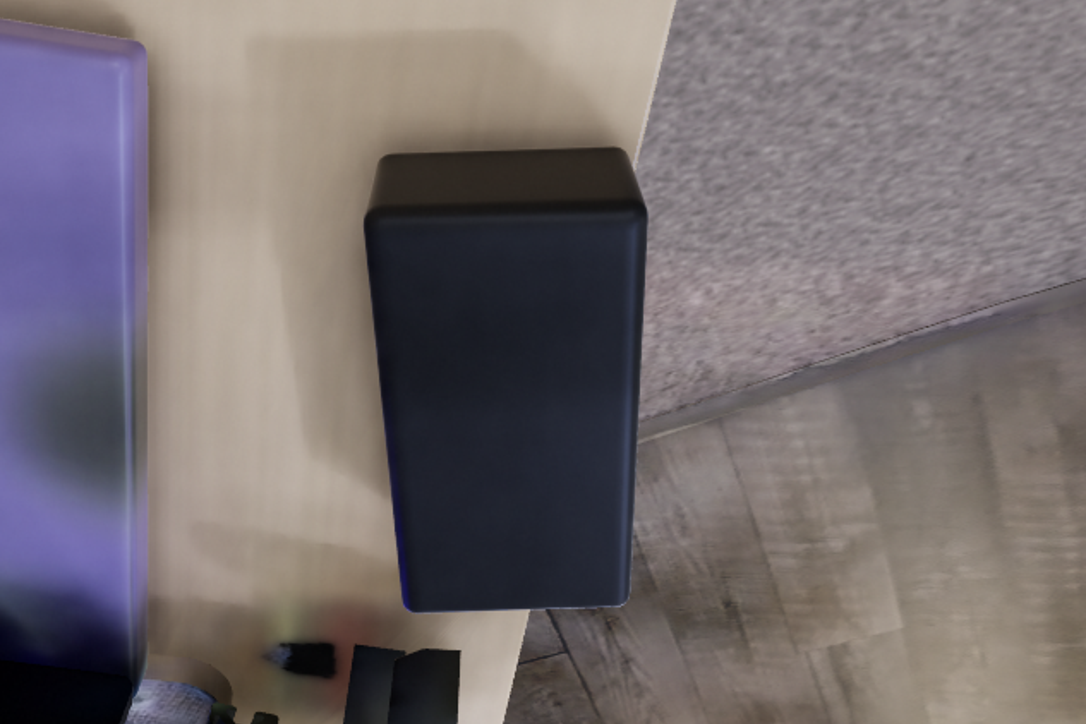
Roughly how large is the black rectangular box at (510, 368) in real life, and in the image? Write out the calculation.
True span ≈ 14.8 cm
Edges: (503, 149), (518, 610)
Span in the image = √((518 − 503)² + (610 − 149)²) = 461 px
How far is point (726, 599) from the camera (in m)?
1.409
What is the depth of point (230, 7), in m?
0.283
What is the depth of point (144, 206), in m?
0.300
